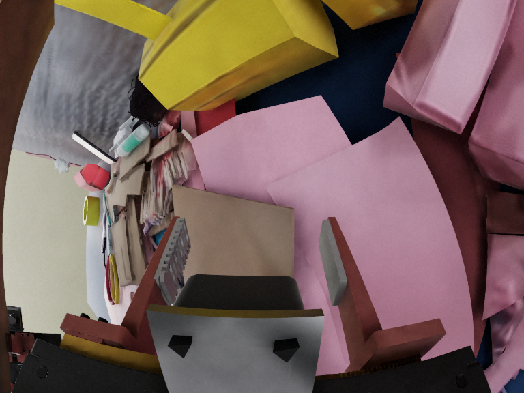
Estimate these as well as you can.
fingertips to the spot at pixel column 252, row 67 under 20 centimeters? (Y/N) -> Y.
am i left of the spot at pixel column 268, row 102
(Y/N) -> Y.
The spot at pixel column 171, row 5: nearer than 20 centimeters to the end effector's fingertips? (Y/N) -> N.
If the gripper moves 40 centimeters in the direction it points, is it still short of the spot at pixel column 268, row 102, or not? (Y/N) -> N.
